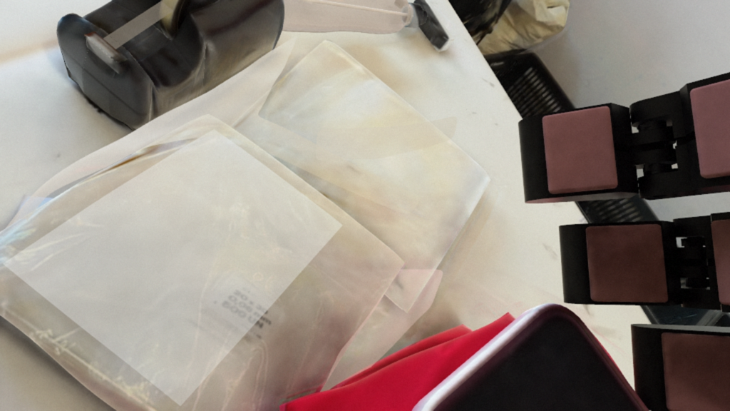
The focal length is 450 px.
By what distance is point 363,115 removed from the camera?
45.0cm

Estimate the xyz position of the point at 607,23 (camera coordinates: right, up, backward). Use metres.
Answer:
(0.855, 0.641, -1.598)

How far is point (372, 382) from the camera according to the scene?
29.9 cm

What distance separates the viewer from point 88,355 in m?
0.269

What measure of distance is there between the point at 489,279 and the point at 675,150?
35.2cm

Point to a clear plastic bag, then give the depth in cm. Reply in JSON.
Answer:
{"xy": [172, 292], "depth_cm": 28.9}

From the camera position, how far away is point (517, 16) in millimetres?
1499

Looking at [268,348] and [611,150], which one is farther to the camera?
[268,348]

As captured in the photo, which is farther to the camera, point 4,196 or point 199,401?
point 4,196

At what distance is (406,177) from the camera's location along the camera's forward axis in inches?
17.11

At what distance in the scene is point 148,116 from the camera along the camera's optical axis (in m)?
0.353

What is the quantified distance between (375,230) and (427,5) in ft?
1.229

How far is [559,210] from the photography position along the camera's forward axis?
0.567 metres

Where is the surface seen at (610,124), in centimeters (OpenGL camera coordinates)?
(6.9, 2.3, -12.7)

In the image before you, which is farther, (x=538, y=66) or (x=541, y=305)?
(x=538, y=66)

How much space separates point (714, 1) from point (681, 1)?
9.0 cm

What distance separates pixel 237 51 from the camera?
41.2cm

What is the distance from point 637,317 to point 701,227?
473mm
